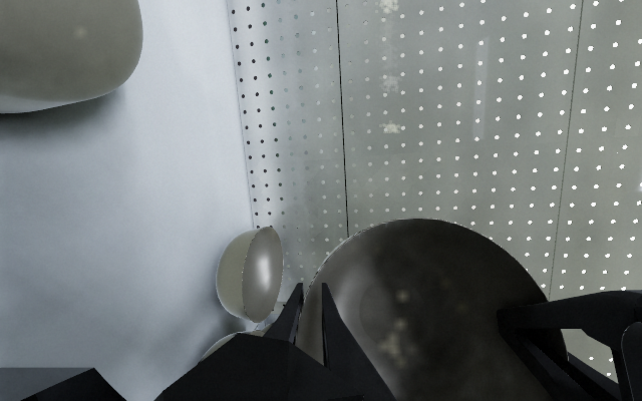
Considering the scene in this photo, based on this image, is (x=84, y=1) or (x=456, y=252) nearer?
(x=84, y=1)

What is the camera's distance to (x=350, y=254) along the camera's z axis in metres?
0.149

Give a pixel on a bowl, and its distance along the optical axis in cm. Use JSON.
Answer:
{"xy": [251, 295], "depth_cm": 31.5}

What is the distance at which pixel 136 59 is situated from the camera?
0.128 metres

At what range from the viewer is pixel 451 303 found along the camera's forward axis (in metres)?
0.151

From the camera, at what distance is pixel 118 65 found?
114mm

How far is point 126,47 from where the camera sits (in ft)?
0.381

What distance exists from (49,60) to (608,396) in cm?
26.7

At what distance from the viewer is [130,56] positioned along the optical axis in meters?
0.121

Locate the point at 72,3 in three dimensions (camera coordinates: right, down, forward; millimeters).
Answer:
(-107, -85, 90)

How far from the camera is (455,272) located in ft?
0.481

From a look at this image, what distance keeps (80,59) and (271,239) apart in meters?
0.278

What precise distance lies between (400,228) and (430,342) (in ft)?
0.289

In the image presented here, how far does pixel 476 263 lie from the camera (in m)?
0.132

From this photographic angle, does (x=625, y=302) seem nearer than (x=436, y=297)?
Yes

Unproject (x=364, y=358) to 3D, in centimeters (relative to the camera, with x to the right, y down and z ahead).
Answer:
(1.5, 5.5, 7.3)

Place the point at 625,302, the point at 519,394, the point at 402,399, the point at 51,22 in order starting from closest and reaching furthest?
1. the point at 625,302
2. the point at 51,22
3. the point at 519,394
4. the point at 402,399

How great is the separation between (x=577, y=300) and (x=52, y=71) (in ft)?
0.739
